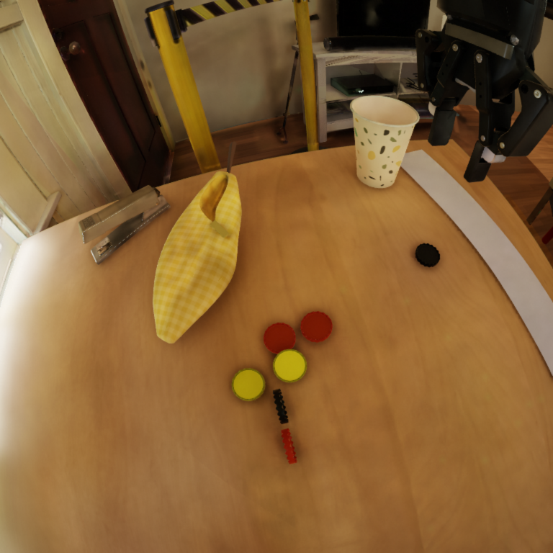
Operator: To pick up the yellow disc @ (284, 365), how wide is it across?
[A] 5.6 centimeters
[B] 3.1 centimeters
Robot: B
Operator: To pick up the red disc @ (320, 322), how wide is it across?
[A] 3.2 centimeters
[B] 1.7 centimeters
Robot: A
Operator: What's the distance from my viewpoint to the sound bar @ (373, 42)?
[A] 60.7 centimeters
[B] 115.4 centimeters
Robot: B
